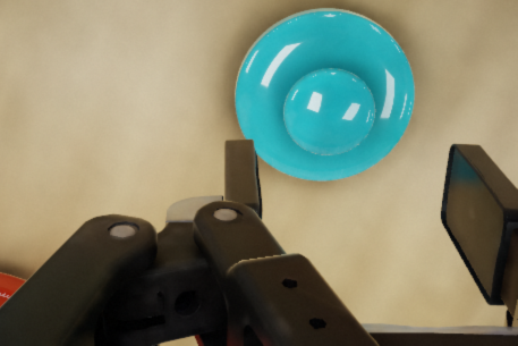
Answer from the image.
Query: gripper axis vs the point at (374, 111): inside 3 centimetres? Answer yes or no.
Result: Yes.
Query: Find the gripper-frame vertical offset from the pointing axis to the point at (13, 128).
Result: Down by 1.1 centimetres.
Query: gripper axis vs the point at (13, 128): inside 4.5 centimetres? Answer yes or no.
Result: No.
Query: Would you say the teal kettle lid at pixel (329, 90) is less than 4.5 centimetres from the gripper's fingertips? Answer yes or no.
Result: Yes.
